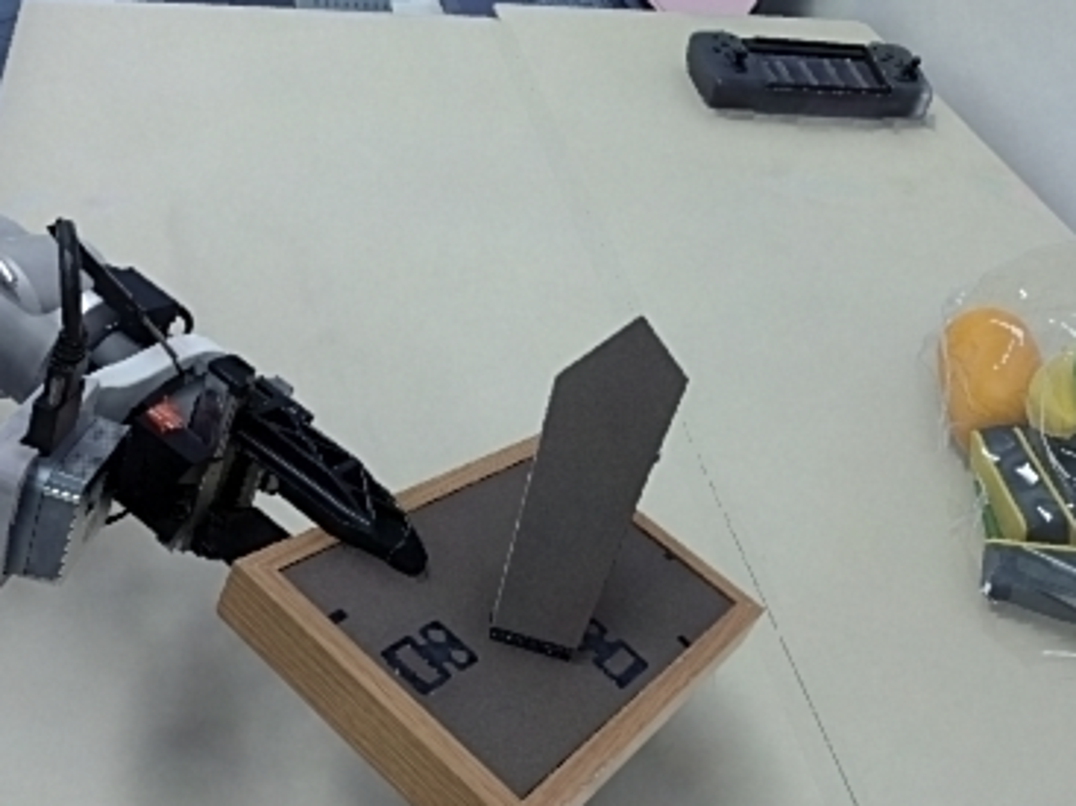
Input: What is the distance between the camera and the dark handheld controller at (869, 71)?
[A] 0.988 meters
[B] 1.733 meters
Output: [A]
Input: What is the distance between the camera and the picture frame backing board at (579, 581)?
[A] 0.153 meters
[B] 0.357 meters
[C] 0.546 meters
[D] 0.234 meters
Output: [B]
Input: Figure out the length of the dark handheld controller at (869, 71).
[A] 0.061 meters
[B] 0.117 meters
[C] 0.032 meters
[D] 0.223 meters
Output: [D]
